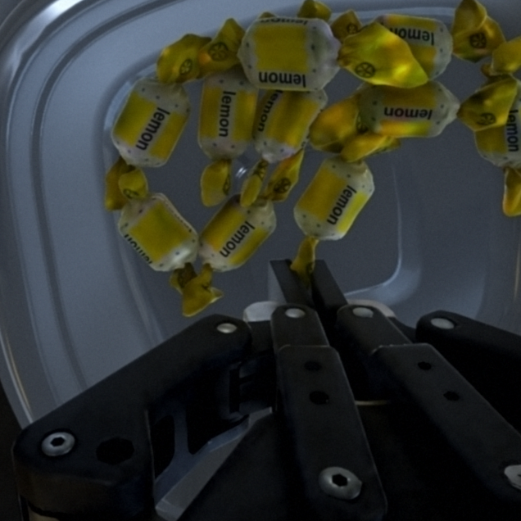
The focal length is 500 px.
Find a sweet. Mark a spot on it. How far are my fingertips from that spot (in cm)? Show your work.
Where the fingertips would meet: at (295, 286), depth ~ 17.1 cm
Sweet: at (348, 173), depth ~ 14.7 cm
Forward = object depth - fingertip depth = 14.7 - 17.1 = -2.4 cm
Right of the fingertips ~ 1.2 cm
Down from the fingertips ~ -3.6 cm
Total distance = sqrt(forward**2 + right**2 + down**2) = sqrt((-2.4)**2 + 1.2**2 + (-3.6)**2) = 4.5 cm
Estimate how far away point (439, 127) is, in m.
0.139
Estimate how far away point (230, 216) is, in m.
0.151
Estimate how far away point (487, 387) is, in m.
0.118
